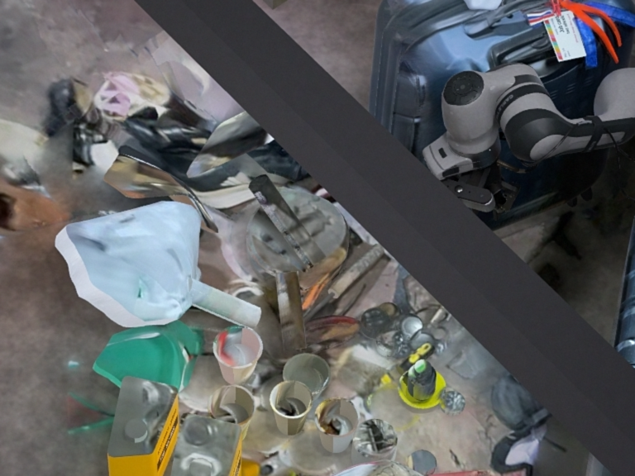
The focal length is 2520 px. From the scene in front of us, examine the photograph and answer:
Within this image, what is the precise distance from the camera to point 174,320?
467.4 centimetres

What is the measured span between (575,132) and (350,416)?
0.761m

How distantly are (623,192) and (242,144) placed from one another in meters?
0.718

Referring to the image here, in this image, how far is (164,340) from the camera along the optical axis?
15.350 feet

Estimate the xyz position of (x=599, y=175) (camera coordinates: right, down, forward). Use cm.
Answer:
(54.2, -12.0, 485.9)

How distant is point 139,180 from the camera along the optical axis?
4.827 metres

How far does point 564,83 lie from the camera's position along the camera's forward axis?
14.673 feet

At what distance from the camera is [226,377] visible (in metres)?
4.716

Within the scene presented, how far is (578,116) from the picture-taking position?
180.84 inches

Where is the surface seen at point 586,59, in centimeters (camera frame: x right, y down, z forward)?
(47.1, -31.2, 441.3)

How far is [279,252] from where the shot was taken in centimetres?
482.1

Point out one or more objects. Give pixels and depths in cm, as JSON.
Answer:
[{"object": "white tube", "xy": [207, 298], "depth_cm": 472.0}, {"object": "white plastic bag", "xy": [145, 253], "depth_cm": 470.0}]

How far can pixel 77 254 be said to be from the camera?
15.407ft

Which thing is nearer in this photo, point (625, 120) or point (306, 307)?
point (625, 120)

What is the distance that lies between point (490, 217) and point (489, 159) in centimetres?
46.8

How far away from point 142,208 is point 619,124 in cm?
99.9

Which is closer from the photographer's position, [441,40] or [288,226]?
[441,40]

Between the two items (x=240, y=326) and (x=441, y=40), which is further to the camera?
(x=240, y=326)
